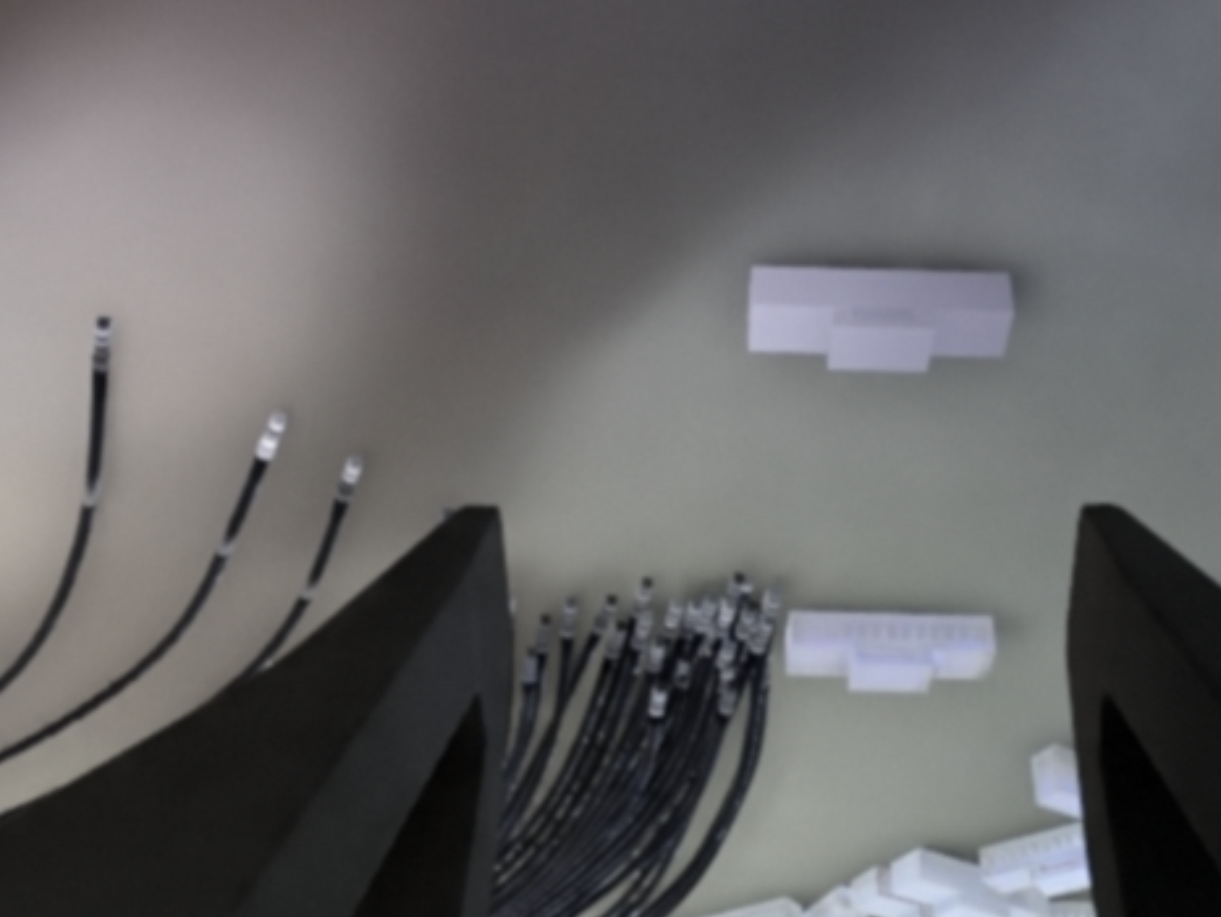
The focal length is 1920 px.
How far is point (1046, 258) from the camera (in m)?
0.208
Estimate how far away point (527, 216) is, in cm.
20.1
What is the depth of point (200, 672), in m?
0.275
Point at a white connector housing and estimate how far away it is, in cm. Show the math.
Position in the image: (821, 313)
Endpoints: (749, 316), (1011, 323)
Apparent size = sqrt((1011 - 749)^2 + (323 - 316)^2) = 262 px
Physical size: about 2.8 cm
Distance = focal length * physical size / apparent size = 1920 * 2.8 / 262 = 20.5 cm
